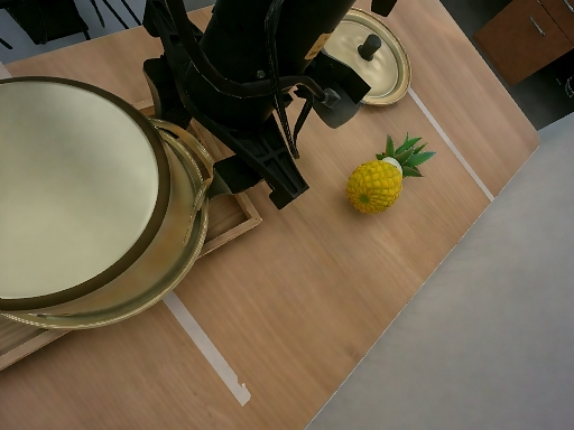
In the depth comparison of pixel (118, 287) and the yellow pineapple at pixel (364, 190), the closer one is pixel (118, 287).
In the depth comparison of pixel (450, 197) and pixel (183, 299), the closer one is pixel (183, 299).
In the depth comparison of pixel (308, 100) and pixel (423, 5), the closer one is pixel (308, 100).
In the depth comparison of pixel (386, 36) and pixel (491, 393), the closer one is pixel (491, 393).
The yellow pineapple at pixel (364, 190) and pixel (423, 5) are 0.440 m apart.
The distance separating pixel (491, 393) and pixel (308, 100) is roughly 0.212 m.
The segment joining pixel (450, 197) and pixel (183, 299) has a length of 0.384 m.
